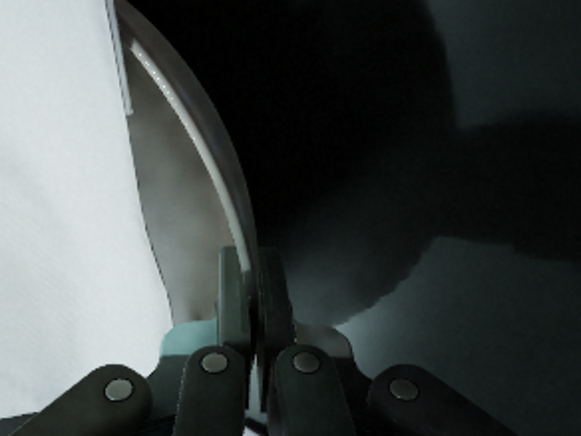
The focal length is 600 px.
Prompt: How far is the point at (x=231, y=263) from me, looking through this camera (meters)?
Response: 0.145 meters.

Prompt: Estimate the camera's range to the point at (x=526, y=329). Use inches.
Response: 7.4 inches.

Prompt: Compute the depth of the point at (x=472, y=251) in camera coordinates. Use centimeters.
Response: 18.2 centimeters.

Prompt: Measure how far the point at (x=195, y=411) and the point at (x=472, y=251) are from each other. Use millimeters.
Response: 108 millimeters.

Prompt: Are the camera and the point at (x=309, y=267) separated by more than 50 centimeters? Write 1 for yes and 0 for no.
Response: 0

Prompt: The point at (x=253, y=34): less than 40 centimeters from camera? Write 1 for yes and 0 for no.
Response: 1

